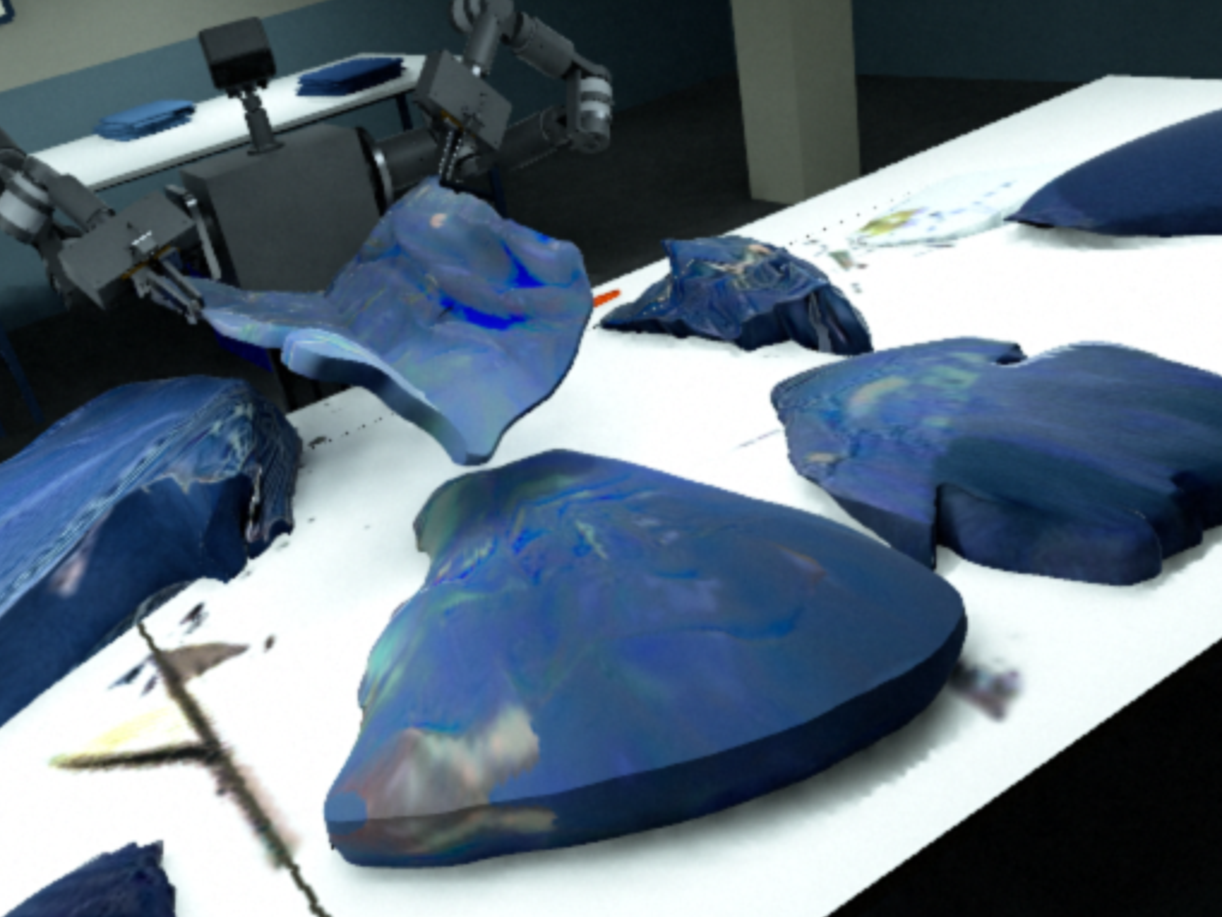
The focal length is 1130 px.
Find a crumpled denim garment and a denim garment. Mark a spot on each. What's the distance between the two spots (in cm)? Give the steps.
Crumpled denim garment: pixel (719, 279), depth: about 177.4 cm
Denim garment: pixel (642, 670), depth: about 103.1 cm
Offset in the image plane: about 55.0 cm
Depth offset = 177.4 - 103.1 = 74.3 cm
Straight-line distance = sqrt(offset in the image plane^2 + depth offset^2) = sqrt(55.0^2 + 74.3^2) = 92.4 cm
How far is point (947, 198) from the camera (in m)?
2.003
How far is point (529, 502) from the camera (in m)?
1.388
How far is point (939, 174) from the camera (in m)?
2.256
